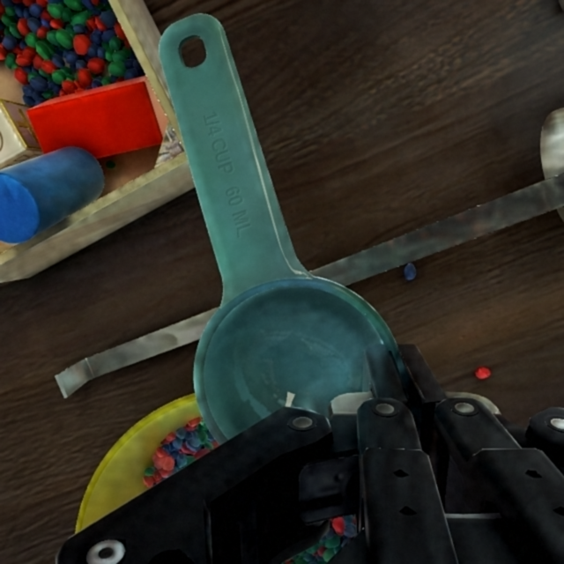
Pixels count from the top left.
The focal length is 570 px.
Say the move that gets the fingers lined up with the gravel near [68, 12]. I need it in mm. left 141 mm, then up 125 mm
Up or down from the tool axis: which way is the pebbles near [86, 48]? up
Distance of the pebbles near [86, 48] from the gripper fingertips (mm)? approx. 228 mm
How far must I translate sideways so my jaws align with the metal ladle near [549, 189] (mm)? right 79 mm
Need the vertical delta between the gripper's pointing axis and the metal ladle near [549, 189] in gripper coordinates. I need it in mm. up 45 mm
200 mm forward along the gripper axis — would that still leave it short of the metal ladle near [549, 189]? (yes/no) no
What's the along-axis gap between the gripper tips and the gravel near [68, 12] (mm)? approx. 154 mm
